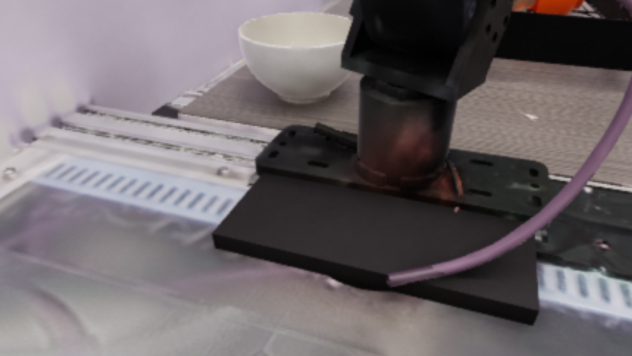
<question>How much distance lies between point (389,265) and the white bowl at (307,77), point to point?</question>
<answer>21.6 centimetres</answer>
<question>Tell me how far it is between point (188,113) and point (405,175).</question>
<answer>23.9 centimetres</answer>
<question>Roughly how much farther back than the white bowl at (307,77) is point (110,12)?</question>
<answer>6.0 centimetres</answer>
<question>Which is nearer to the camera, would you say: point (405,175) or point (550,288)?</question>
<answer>point (550,288)</answer>
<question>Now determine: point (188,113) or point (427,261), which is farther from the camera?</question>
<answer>point (188,113)</answer>
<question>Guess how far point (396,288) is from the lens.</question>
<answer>22.9 centimetres</answer>
